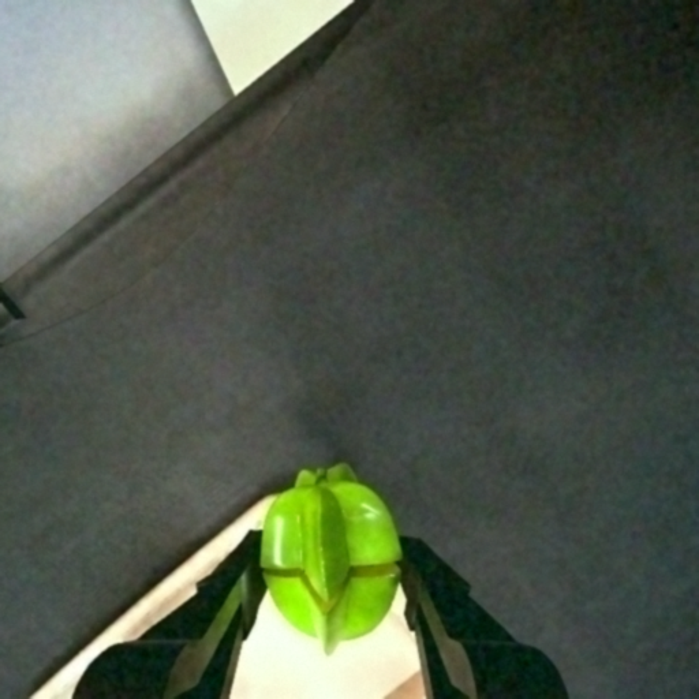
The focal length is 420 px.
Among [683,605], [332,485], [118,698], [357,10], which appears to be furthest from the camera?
[683,605]

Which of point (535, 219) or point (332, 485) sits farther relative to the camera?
point (535, 219)

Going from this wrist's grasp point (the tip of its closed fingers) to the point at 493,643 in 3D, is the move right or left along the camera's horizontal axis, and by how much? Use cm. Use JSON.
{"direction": "right", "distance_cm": 4.1}

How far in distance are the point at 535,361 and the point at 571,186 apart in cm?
8.3

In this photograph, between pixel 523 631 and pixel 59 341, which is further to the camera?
pixel 523 631

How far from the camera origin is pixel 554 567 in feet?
0.746

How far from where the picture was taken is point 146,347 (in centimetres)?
20.5

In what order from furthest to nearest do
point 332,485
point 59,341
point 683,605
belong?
point 683,605 → point 59,341 → point 332,485

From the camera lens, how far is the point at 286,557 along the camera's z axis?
149mm

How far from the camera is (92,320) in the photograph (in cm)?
20.2

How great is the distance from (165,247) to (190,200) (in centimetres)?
2.5

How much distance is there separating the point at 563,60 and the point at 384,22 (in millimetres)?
81

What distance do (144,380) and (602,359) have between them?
0.228 m

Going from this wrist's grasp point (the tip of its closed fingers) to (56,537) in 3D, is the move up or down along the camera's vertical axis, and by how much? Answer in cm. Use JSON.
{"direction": "down", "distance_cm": 2.1}

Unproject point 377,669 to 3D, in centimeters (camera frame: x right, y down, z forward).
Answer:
(1.6, 18.0, 23.4)

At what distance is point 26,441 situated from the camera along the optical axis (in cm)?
21.3

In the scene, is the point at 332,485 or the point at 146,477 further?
the point at 146,477

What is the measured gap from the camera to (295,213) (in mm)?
195

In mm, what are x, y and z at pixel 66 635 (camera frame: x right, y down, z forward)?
(-157, 159, 232)

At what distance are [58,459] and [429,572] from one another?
19.3 centimetres

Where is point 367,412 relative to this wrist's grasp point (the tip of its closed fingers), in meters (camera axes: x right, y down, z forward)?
(0.015, -0.046, 0.043)

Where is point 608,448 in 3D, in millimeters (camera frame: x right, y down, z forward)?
(134, 51, 216)

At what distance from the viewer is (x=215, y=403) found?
0.210 meters

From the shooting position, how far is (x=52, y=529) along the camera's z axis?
22.1 centimetres

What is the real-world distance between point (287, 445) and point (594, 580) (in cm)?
18.4

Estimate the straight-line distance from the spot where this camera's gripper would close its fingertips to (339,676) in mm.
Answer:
124

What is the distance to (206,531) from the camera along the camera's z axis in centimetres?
22.2
